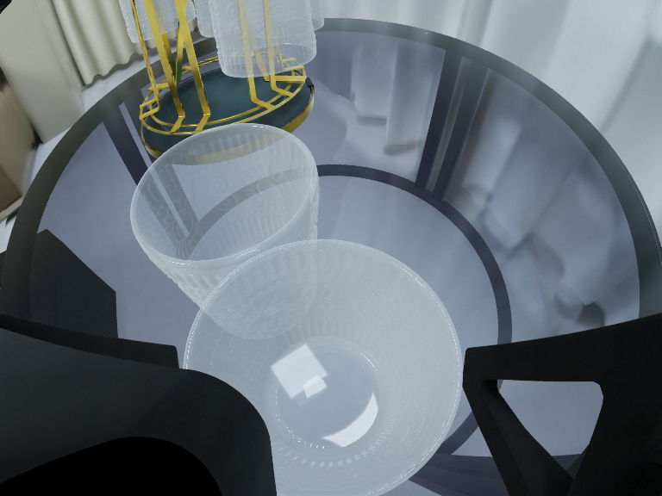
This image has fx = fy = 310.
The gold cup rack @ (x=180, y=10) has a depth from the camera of 16.6 cm.
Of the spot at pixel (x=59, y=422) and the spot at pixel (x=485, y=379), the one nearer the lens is the spot at pixel (x=59, y=422).
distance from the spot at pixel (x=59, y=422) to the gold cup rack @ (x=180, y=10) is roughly 25.8 cm
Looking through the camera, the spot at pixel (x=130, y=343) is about 7.0 cm away.
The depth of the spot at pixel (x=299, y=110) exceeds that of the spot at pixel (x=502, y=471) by 22.6 cm.
